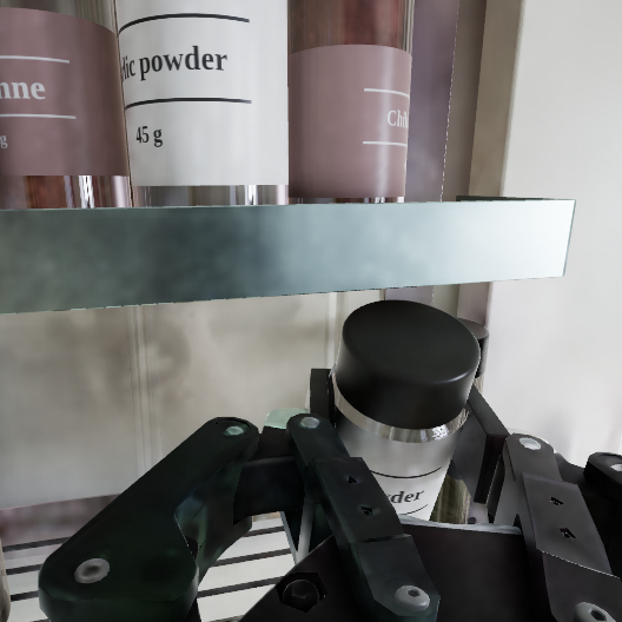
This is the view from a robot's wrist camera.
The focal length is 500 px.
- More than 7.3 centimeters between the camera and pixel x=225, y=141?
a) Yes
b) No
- a) Yes
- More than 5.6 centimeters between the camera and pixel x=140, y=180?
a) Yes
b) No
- a) Yes
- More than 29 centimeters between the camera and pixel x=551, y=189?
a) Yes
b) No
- b) No
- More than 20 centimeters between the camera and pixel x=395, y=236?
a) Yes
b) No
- b) No
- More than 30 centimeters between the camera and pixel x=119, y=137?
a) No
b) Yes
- a) No
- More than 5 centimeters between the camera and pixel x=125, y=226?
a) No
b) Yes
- b) Yes
